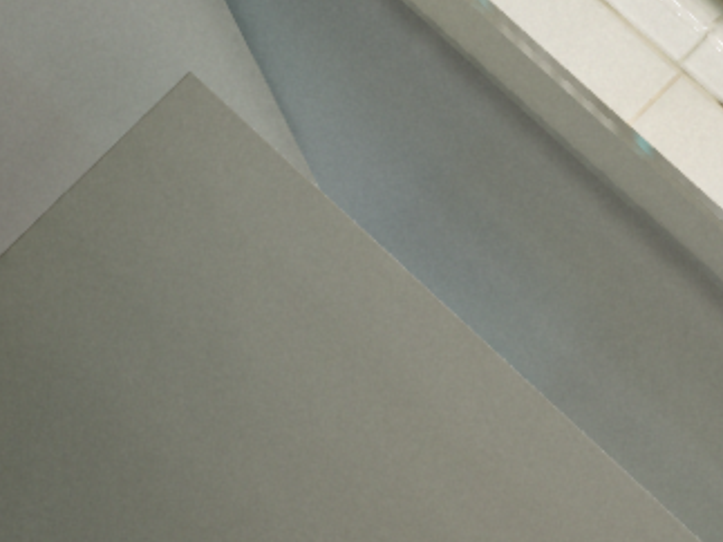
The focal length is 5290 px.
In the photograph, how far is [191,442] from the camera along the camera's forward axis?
162.0cm

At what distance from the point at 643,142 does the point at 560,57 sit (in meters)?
1.362

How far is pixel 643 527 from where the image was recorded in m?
1.587

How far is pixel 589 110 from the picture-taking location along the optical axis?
4.537 feet

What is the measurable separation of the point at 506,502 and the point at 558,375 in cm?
11.1

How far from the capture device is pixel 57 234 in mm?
1651

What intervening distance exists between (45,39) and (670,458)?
9.47 inches

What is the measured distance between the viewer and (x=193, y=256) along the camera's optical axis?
1.641 m

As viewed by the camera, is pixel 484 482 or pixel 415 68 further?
pixel 484 482

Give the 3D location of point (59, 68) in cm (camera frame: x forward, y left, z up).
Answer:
(159.3, 9.1, 6.1)

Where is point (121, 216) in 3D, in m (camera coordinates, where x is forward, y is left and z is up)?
(1.649, 0.075, 0.017)

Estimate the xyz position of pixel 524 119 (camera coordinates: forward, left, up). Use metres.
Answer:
(1.395, -0.043, 0.040)

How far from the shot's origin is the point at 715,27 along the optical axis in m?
2.732

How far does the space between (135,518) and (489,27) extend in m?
0.280

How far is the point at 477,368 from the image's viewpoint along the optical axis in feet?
5.292

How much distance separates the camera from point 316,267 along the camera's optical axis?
163.3 centimetres

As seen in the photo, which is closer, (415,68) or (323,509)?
(415,68)

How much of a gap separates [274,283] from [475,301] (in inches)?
4.21

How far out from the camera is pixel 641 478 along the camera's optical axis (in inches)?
68.16

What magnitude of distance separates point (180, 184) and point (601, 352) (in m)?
0.149

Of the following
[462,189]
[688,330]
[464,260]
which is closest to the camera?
[688,330]

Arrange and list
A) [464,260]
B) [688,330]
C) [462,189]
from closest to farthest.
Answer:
1. [688,330]
2. [462,189]
3. [464,260]

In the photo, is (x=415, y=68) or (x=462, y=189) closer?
(x=415, y=68)
